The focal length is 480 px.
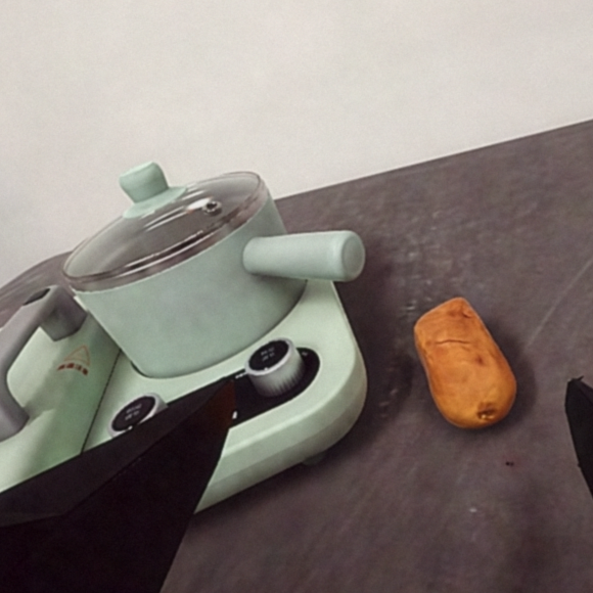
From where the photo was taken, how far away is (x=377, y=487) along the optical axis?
288 mm

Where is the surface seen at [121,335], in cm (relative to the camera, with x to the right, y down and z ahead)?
(-11.7, 2.4, 36.6)

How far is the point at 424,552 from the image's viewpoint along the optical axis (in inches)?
9.69

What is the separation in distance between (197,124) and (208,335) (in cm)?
55.2

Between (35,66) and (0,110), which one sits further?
(0,110)

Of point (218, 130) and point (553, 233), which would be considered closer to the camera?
point (553, 233)

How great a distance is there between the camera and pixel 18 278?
1020mm

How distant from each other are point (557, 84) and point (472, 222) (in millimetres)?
280

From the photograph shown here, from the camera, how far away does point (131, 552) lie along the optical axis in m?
0.098

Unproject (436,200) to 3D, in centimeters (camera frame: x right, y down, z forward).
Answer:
(17.5, -12.0, 56.8)

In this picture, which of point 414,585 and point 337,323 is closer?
point 414,585

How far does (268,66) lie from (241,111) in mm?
87

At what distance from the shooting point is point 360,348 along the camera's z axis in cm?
39.9

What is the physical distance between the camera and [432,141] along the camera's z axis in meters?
0.683

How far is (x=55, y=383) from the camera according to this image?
14.28 inches

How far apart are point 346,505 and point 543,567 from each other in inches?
4.37

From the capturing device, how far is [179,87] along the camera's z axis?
0.769 metres
